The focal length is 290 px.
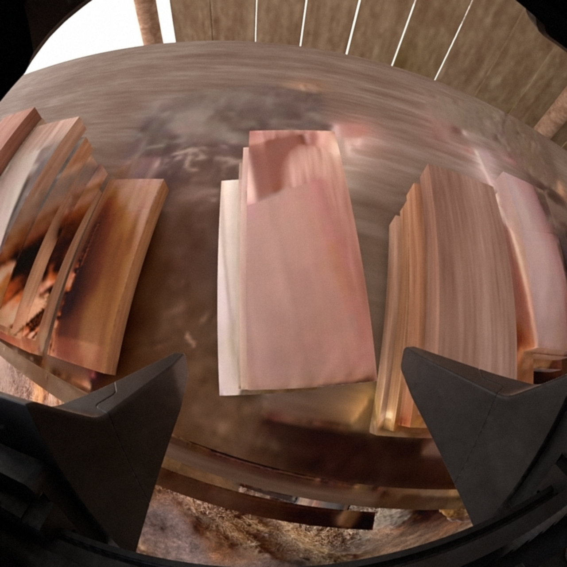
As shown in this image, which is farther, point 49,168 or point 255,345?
point 49,168

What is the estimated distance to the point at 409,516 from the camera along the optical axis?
1.853ft

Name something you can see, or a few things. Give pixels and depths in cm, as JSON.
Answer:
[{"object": "orange-brown plank", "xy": [106, 241], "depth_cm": 24.5}]

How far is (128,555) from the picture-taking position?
0.095ft

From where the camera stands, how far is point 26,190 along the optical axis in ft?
0.575

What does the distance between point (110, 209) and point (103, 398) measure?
26.2cm

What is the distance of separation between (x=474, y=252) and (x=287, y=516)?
0.252 metres

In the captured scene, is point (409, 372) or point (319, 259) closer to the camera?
point (409, 372)

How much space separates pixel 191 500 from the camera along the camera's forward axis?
2.214ft

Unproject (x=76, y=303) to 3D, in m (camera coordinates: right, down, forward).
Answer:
(-0.191, 0.019, 0.221)

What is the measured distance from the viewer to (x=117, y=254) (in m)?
0.240

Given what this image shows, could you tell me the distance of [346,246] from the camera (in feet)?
0.595

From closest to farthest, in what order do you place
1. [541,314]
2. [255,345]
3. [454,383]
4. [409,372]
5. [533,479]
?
1. [533,479]
2. [454,383]
3. [409,372]
4. [255,345]
5. [541,314]

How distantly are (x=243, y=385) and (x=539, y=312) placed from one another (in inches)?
10.08

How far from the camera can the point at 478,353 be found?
157 mm

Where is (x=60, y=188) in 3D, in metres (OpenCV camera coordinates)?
(-0.212, -0.090, 0.209)

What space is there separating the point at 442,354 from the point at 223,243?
0.191 meters

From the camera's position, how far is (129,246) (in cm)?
24.3
